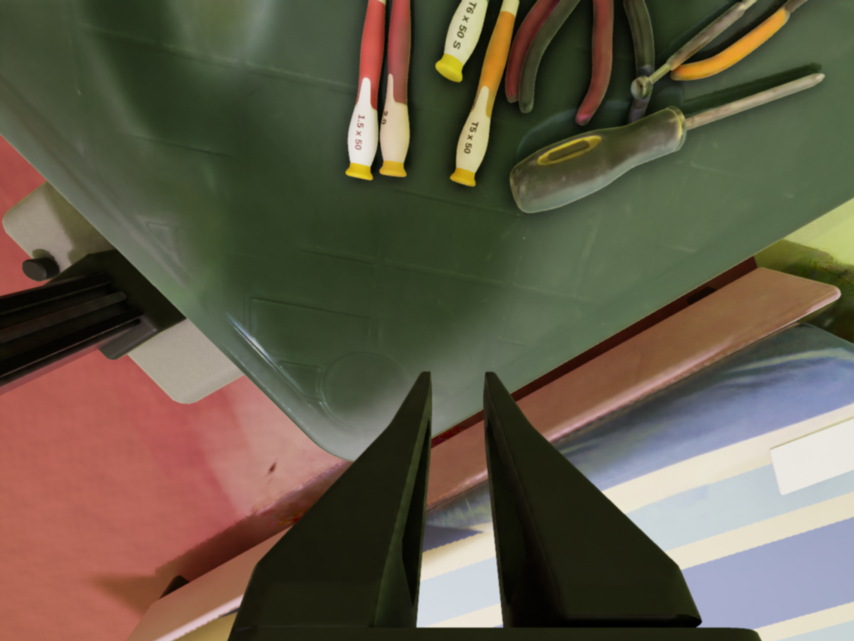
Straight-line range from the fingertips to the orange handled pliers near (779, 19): 24 centimeters.
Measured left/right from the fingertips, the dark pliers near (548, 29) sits 4 centimeters to the right.
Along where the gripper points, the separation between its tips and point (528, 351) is 10 centimeters.
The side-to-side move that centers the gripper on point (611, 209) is 9 centimeters to the right.
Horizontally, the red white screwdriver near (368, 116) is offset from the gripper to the left.
